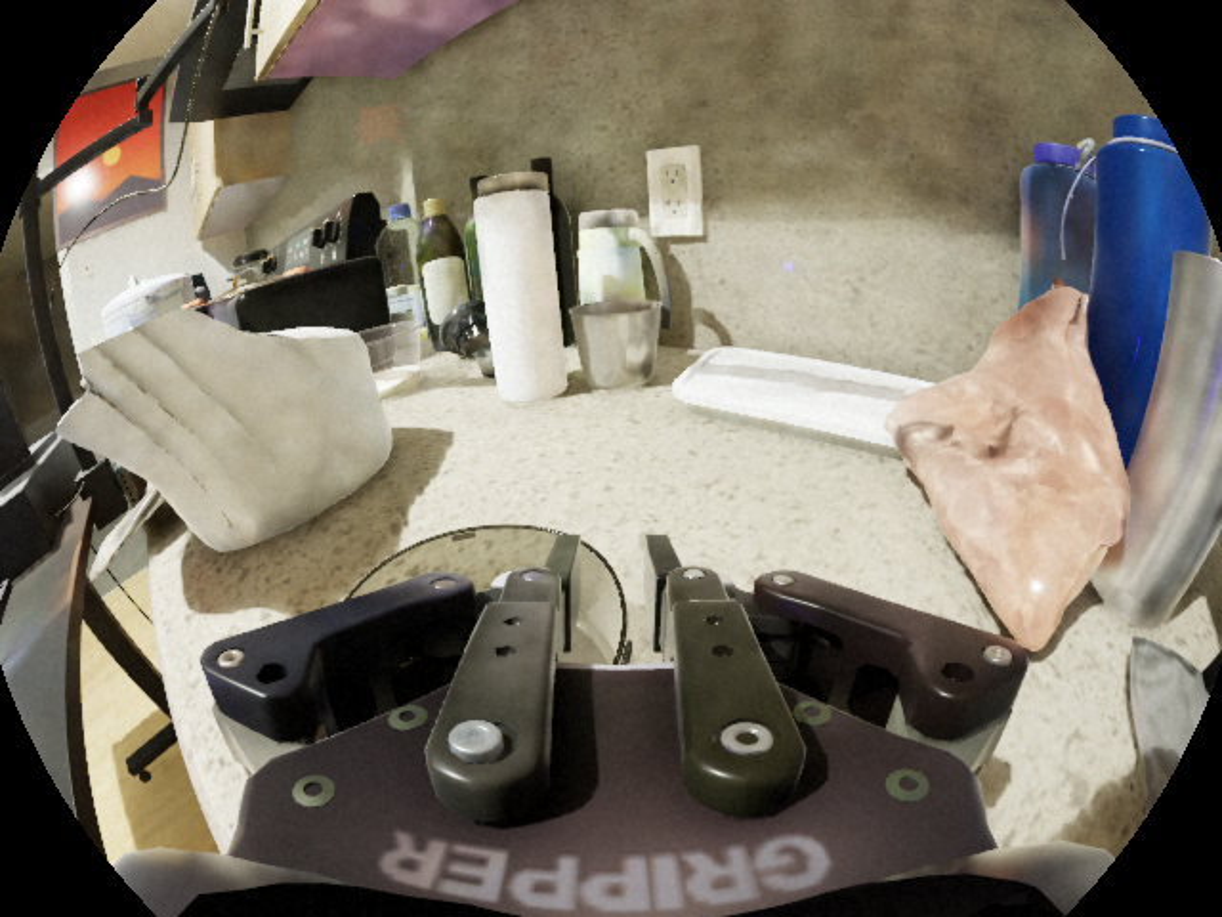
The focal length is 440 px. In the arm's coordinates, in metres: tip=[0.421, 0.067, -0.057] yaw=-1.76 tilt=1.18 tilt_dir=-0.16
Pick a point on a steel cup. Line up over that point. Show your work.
Steel cup: pixel (608, 365)
Spot straight below the gripper: (615, 600)
Gap right in the picture ≈ -0.006 m
Gap up in the picture ≈ 0.307 m
Picture right, in the arm's axes = (cos(yaw), sin(yaw)) = (cos(-1.76), sin(-1.76)) = (-0.188, -0.982)
Picture up, in the arm's axes = (-sin(yaw), cos(yaw)) = (0.982, -0.188)
Move = gap right × picture right + gap up × picture up = -0.006 × (-0.188, -0.982) + 0.307 × (0.982, -0.188) = (0.303, -0.052) m
New position = tip + move = (0.421, 0.067) + (0.303, -0.052) = (0.724, 0.015) m
Length of the move = √(0.303² + (-0.052)²) = 0.307 m
Lined up before the move (within 0.02 m)? 0.307 ≥ 0.02, so no
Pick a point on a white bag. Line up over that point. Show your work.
White bag: pixel (203, 419)
Spot straight below the gripper: (615, 600)
Gap right in the picture ≈ -0.237 m
Gap up in the picture ≈ 0.066 m
Picture right, in the arm's axes = (cos(yaw), sin(yaw)) = (cos(-1.76), sin(-1.76)) = (-0.188, -0.982)
Picture up, in the arm's axes = (-sin(yaw), cos(yaw)) = (0.982, -0.188)
Move = gap right × picture right + gap up × picture up = -0.237 × (-0.188, -0.982) + 0.066 × (0.982, -0.188) = (0.109, 0.220) m
New position = tip + move = (0.421, 0.067) + (0.109, 0.220) = (0.530, 0.287) m
Length of the move = √(0.109² + 0.220²) = 0.246 m
Lined up before the move (within 0.02 m)? 0.246 ≥ 0.02, so no
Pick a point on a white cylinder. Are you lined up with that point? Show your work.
White cylinder: pixel (501, 247)
Spot straight below the gripper: (615, 600)
Gap right in the picture ≈ -0.093 m
Gap up in the picture ≈ 0.298 m
Picture right, in the arm's axes = (cos(yaw), sin(yaw)) = (cos(-1.76), sin(-1.76)) = (-0.188, -0.982)
Picture up, in the arm's axes = (-sin(yaw), cos(yaw)) = (0.982, -0.188)
Move = gap right × picture right + gap up × picture up = -0.093 × (-0.188, -0.982) + 0.298 × (0.982, -0.188) = (0.310, 0.035) m
New position = tip + move = (0.421, 0.067) + (0.310, 0.035) = (0.731, 0.102) m
Length of the move = √(0.310² + 0.035²) = 0.312 m
Lined up (within 0.02 m)? 0.312 ≥ 0.02, so no
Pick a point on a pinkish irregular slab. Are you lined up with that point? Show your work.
Pinkish irregular slab: pixel (993, 447)
Spot straight below the gripper: (615, 600)
Gap right in the picture ≈ 0.210 m
Gap up in the picture ≈ 0.057 m
Picture right, in the arm's axes = (cos(yaw), sin(yaw)) = (cos(-1.76), sin(-1.76)) = (-0.188, -0.982)
Picture up, in the arm's axes = (-sin(yaw), cos(yaw)) = (0.982, -0.188)
Move = gap right × picture right + gap up × picture up = 0.210 × (-0.188, -0.982) + 0.057 × (0.982, -0.188) = (0.016, -0.217) m
New position = tip + move = (0.421, 0.067) + (0.016, -0.217) = (0.437, -0.150) m
Length of the move = √(0.016² + (-0.217)²) = 0.218 m
Lined up (within 0.02 m)? 0.218 ≥ 0.02, so no
